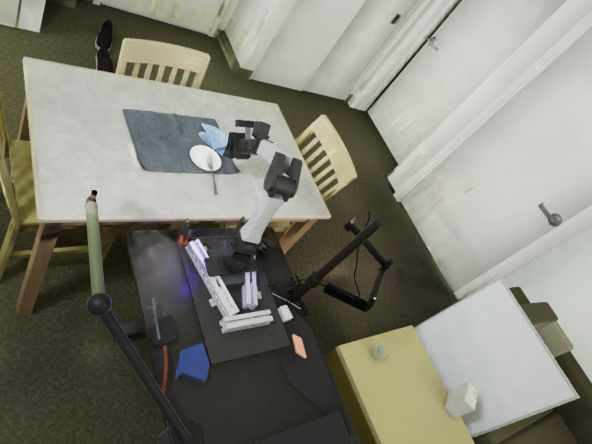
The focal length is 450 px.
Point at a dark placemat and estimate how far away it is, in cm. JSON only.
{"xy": [163, 144], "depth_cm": 180.4}
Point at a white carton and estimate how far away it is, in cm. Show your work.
Location: (456, 407)
Edge pixels: (444, 407), (477, 393)
Size in pixels = √((477 − 444)² + (407 − 393)²) = 36 px
Physical size ≈ 17.1 cm
Distance from the camera = focal length × physical size / size in pixels = 450 × 17.1 / 36 = 213.8 cm
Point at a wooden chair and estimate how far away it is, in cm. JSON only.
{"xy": [27, 219], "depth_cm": 163.8}
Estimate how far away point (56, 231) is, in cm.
146.5
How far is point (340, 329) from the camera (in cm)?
270.3
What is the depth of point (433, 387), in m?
2.188
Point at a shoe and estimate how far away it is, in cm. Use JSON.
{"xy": [102, 37], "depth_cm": 310.7}
